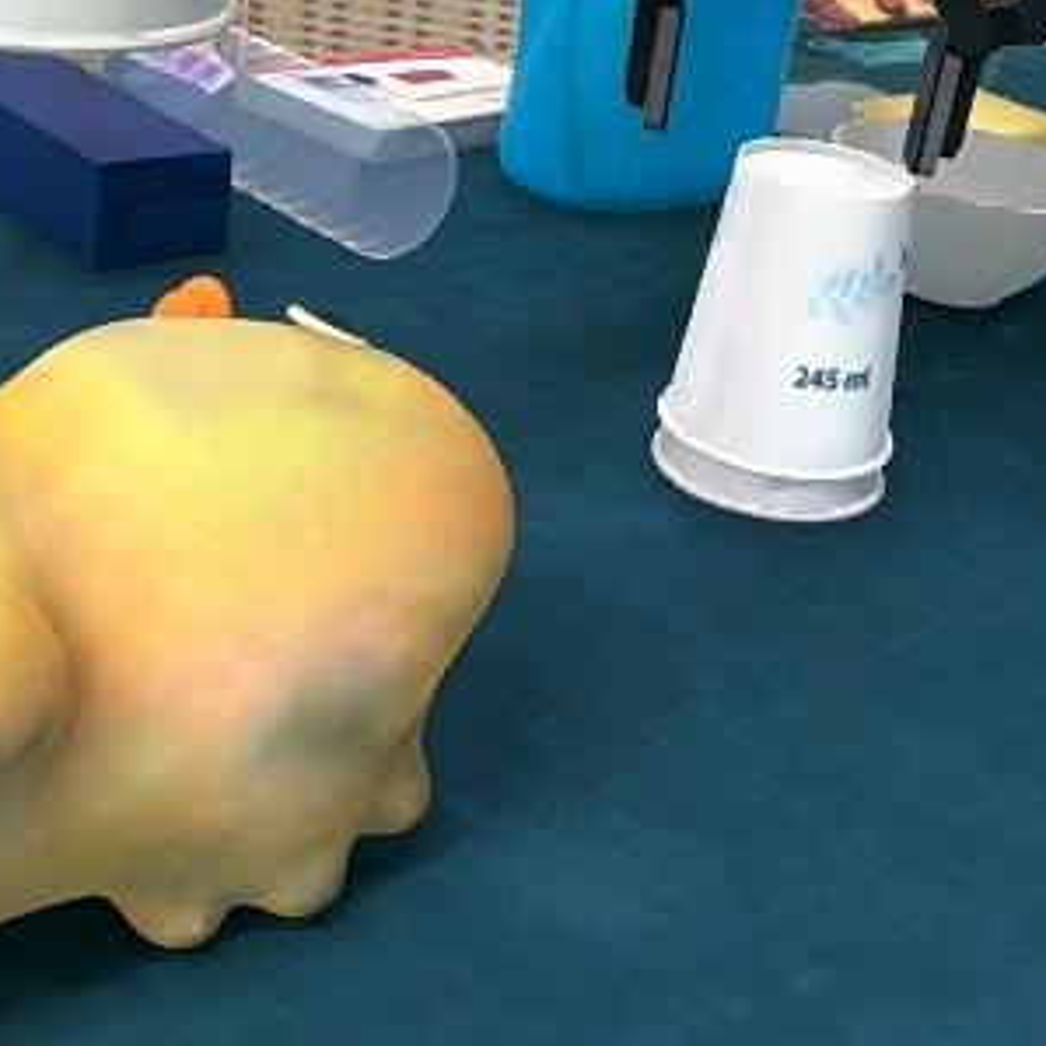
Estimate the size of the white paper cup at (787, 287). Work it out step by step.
Actual size ≈ 10.7 cm
Edges: (770, 479), (801, 140)
Size in the image = √((801 − 770)² + (479 − 140)²) = 340 px
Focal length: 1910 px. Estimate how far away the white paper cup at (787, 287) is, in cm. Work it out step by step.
Distance from the camera = focal length × actual size / size in the image = 1910 × 10.7 / 340 = 60.1 cm
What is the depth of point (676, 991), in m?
0.382
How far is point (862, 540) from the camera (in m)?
0.577
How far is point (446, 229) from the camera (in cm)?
75.0
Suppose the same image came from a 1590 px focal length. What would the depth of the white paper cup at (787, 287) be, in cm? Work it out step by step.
Distance from the camera = focal length × actual size / size in the image = 1590 × 10.7 / 340 = 50.0 cm
